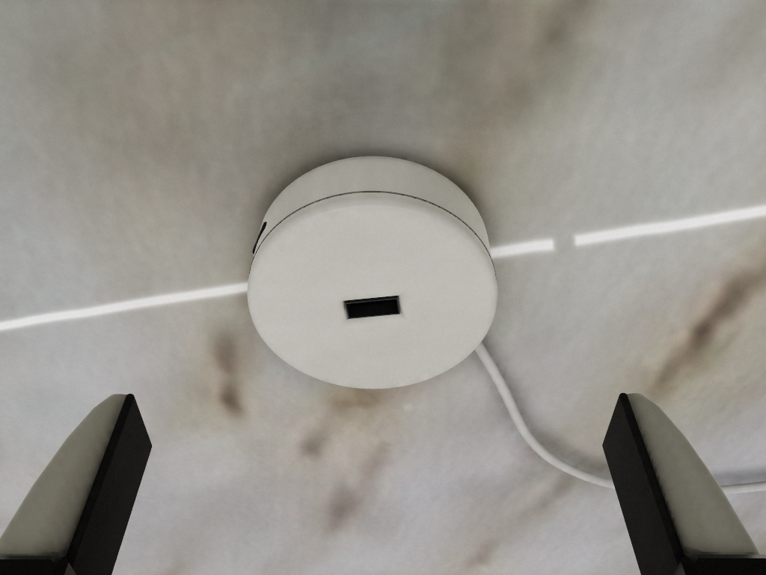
Planning a pinch grasp: is the white round docking station near column 332, row 267 narrower than the 4cm finger gap?
no
